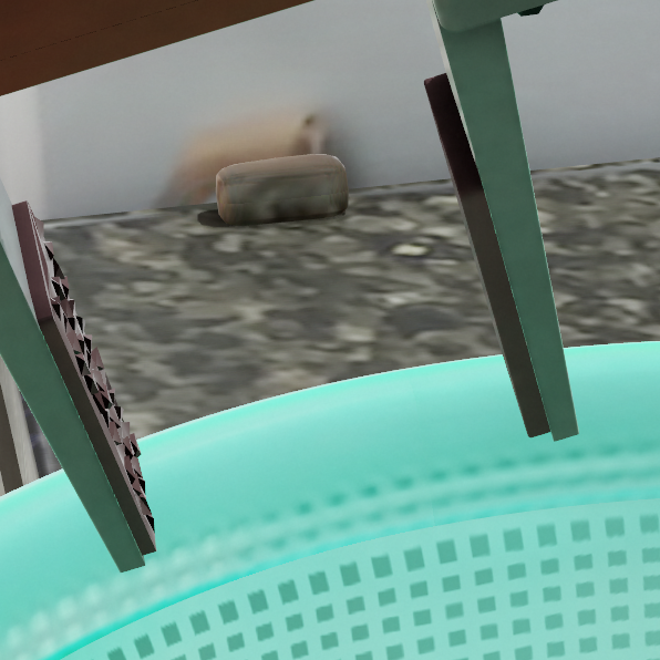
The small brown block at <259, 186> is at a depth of 1051 millimetres.
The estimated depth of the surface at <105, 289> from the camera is 1014 millimetres.
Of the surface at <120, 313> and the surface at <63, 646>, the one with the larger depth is the surface at <120, 313>.
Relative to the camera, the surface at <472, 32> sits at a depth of 443 millimetres.
